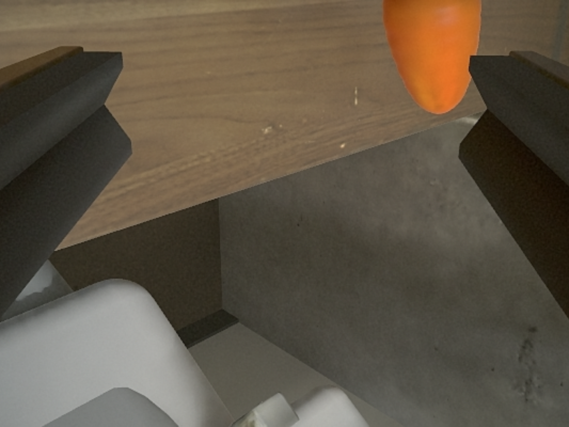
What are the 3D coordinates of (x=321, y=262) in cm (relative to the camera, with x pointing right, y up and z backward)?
(8.0, -10.4, -134.0)

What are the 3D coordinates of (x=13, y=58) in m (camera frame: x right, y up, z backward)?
(-0.119, 0.068, -0.279)

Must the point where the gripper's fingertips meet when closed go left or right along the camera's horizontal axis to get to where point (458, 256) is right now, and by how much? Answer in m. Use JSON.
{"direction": "right", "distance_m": 0.298}

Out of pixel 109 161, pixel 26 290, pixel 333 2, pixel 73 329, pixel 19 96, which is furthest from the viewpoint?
pixel 26 290

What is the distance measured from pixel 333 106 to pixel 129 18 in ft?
0.546

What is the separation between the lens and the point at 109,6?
30.2cm

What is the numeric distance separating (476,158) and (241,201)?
1.380m

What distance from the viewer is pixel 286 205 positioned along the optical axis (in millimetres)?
1372

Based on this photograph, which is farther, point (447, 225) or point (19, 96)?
point (447, 225)

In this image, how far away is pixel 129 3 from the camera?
0.308 metres

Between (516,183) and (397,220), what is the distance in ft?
3.521

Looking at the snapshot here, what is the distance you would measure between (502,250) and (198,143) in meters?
0.770

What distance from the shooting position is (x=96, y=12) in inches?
11.74

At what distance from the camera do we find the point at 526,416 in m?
1.067

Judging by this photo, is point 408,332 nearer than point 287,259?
Yes

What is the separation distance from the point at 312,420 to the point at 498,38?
389 millimetres

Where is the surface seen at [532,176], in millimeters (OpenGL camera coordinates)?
(37, 5, -92)

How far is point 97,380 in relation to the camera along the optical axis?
0.558 m

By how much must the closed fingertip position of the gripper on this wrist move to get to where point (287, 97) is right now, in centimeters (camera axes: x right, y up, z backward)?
(0.0, 5.0, -27.3)

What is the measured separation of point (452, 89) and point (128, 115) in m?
0.163

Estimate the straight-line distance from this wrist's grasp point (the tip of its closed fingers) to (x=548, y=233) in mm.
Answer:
62

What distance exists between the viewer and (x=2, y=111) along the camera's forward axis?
3.08 inches

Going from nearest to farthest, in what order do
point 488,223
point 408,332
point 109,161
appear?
1. point 109,161
2. point 488,223
3. point 408,332

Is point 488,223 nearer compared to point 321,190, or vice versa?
point 488,223

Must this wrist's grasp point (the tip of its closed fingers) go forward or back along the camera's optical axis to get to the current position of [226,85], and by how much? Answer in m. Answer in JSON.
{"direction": "forward", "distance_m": 0.237}

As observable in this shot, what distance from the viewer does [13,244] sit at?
0.078m

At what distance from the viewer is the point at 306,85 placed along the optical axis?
41.0 centimetres
